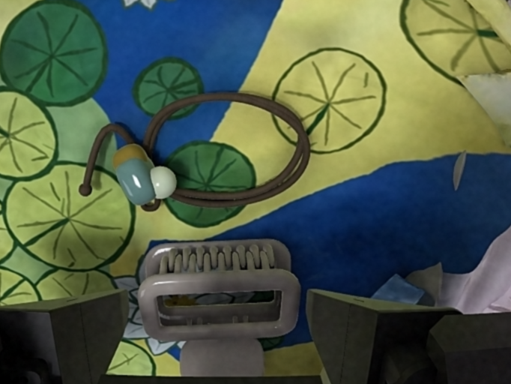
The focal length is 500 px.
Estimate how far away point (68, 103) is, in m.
0.169
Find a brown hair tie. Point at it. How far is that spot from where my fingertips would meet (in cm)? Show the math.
Where the fingertips would meet: pixel (217, 298), depth ≈ 20.3 cm
Brown hair tie: pixel (155, 183), depth ≈ 16.8 cm
Forward = object depth − fingertip depth = 16.8 − 20.3 = -3.5 cm
Right of the fingertips ≈ -2.1 cm
Down from the fingertips ≈ -4.3 cm
Distance = √(forward² + right² + down²) = √((-3.5)² + (-2.1)² + (-4.3)²) = 5.9 cm
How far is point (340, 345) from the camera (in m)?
0.158
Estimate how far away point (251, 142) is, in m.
0.184
